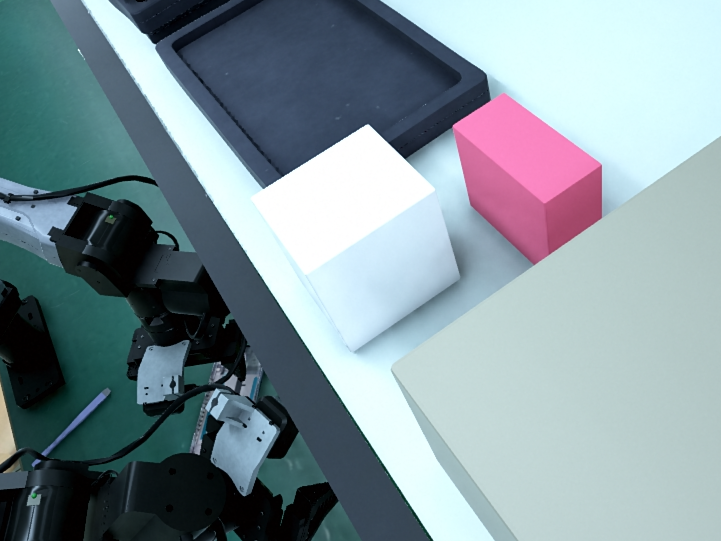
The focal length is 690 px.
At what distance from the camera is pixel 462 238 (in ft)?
1.313

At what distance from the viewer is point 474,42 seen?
500 mm

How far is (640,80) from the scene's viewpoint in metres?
0.434

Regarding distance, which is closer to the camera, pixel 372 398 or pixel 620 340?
pixel 620 340

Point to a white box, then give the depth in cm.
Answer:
[376, 263], 33.7 cm

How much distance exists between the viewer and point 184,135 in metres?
0.529

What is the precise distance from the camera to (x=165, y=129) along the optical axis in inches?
21.28

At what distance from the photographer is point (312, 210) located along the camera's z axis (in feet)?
1.110

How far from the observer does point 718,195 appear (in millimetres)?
257

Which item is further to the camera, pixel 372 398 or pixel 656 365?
pixel 372 398

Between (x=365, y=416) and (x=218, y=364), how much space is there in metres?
0.653

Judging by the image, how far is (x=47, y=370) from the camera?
1030 mm

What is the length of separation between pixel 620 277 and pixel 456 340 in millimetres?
64

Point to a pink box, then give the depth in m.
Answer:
(522,154), 0.335 m

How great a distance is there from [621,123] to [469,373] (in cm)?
24.7

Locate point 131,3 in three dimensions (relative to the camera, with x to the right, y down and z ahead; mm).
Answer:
(-193, -225, 581)

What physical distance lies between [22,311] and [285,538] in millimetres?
719

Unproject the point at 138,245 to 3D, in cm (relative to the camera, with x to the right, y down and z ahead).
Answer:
(-22.6, -2.6, 70.8)

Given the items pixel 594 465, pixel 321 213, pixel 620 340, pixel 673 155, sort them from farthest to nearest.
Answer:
pixel 673 155 → pixel 321 213 → pixel 620 340 → pixel 594 465
